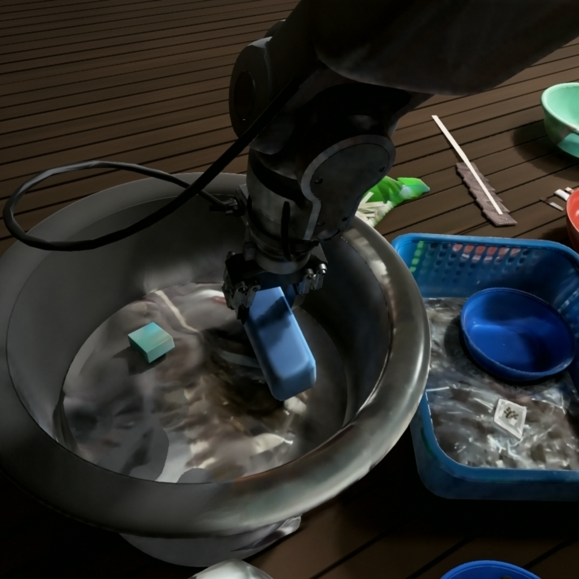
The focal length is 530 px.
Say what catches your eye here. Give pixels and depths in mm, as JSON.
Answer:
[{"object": "grey-brown layered strip", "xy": [477, 184], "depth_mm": 1156}, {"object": "pale turquoise box", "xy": [158, 340], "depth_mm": 572}, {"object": "blue bowl", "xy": [500, 322], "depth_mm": 881}, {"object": "blue glasses case", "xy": [269, 307], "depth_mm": 564}]

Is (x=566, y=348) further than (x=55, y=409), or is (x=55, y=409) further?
(x=566, y=348)

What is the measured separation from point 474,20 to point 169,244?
20.31 inches

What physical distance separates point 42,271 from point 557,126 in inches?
45.48

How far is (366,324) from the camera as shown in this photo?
577 millimetres

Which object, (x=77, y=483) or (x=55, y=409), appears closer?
(x=77, y=483)

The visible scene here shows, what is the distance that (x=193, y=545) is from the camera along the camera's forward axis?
20.55 inches

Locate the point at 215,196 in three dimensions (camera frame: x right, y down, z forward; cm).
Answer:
(-8.8, -11.1, 63.5)

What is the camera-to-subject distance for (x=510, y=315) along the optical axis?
0.880 m

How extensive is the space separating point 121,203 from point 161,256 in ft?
0.302

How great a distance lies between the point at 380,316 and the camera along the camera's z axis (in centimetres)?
53.9

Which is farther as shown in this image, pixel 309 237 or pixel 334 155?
pixel 309 237

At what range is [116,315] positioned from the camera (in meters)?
0.644

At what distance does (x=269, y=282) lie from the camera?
49.5 centimetres

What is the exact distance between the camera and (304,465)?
15.57 inches

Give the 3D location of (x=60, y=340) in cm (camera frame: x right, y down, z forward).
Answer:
(-25.1, 5.6, 58.6)

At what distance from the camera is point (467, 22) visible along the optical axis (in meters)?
0.197

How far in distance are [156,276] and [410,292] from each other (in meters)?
0.329
